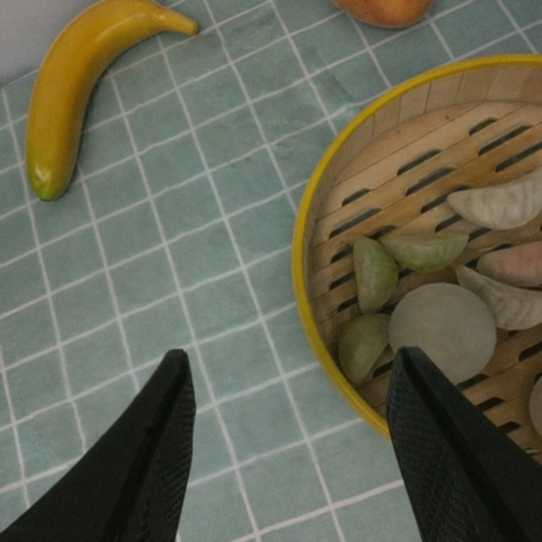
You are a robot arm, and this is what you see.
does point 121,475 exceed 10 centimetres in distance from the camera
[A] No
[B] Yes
A
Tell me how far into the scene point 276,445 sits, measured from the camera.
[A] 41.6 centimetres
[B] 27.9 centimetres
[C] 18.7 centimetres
B
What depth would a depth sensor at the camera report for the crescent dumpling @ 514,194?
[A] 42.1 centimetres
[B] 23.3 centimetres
B
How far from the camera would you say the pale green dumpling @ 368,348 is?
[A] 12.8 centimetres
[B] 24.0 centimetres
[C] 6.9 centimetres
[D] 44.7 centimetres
B
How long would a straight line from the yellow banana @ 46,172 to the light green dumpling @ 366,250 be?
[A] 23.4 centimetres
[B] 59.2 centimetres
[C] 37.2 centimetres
A
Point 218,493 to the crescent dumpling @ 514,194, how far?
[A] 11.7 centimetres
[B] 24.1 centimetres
B
